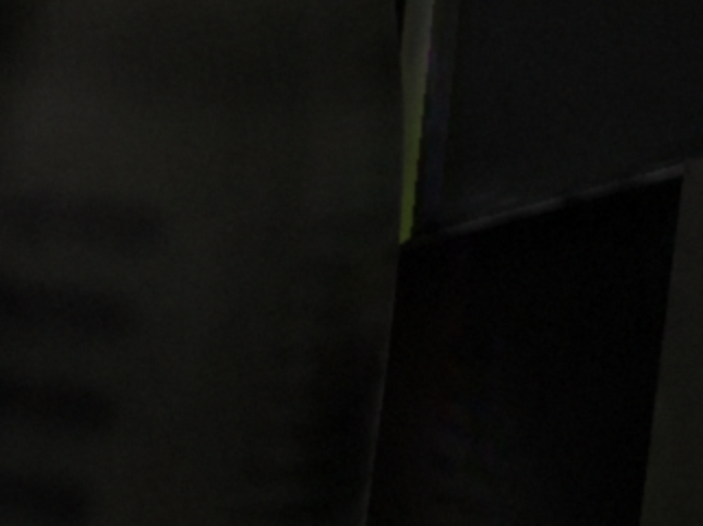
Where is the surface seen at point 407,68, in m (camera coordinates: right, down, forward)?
(0.004, -0.013, 0.111)

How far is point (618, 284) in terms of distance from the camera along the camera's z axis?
0.116 meters

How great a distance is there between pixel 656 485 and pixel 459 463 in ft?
0.088

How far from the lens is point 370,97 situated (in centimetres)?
9.3

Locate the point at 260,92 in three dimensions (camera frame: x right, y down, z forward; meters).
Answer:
(-0.005, -0.009, 0.089)

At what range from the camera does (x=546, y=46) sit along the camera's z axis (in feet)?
0.335

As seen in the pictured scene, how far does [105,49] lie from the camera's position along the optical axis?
89mm

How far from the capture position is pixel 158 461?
8.8 cm

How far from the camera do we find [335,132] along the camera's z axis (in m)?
0.091

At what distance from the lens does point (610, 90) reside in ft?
0.336

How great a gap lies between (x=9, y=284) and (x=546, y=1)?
3.9 centimetres

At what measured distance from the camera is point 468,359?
11.5 centimetres

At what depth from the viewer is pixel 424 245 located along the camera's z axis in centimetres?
11.5

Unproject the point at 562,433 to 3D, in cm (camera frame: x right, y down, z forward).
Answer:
(1.5, 1.2, 11.5)
